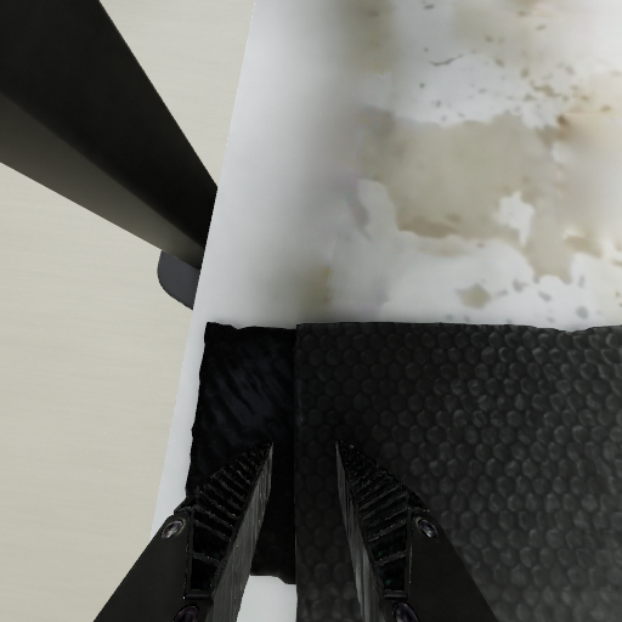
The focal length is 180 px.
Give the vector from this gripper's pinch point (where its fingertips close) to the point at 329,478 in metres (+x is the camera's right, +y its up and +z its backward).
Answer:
(0.015, -0.017, -0.009)

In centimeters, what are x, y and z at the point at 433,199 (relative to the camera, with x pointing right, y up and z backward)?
(10.1, 9.2, -14.9)

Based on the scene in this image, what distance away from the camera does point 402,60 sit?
0.163 metres

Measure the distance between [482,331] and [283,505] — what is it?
0.584 feet

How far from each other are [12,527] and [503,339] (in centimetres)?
176.2

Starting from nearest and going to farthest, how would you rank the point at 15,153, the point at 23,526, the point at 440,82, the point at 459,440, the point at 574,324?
the point at 459,440
the point at 574,324
the point at 440,82
the point at 15,153
the point at 23,526

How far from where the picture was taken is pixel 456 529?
0.360 ft

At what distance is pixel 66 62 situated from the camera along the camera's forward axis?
6.30 inches

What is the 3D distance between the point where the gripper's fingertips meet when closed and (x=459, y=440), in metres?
0.099

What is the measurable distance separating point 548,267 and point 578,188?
77 millimetres

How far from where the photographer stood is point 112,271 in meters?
0.874

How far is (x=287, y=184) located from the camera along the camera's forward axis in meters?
0.148

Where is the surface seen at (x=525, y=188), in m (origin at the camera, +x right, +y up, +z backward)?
(0.180, 0.102, -0.151)

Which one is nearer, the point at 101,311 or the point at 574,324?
the point at 574,324

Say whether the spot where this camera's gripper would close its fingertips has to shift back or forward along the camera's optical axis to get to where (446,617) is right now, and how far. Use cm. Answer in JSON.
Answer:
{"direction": "back", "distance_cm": 6.3}

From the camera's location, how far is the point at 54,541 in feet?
2.477

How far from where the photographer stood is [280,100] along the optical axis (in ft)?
0.517

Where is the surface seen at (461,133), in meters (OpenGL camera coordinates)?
(0.127, 0.151, -0.153)

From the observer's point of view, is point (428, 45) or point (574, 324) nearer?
point (574, 324)

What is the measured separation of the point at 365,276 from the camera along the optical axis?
142 mm

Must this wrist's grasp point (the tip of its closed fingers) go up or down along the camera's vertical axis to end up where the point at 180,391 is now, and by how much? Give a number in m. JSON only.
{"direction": "up", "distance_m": 0.029}

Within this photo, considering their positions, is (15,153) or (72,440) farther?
(72,440)

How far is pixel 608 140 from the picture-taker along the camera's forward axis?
15.5 cm

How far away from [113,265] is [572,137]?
1.388 meters

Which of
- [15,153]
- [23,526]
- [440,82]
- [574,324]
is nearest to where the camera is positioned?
[574,324]

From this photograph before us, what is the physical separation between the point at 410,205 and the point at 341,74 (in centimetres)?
13.6

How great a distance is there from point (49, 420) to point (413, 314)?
1.489 m
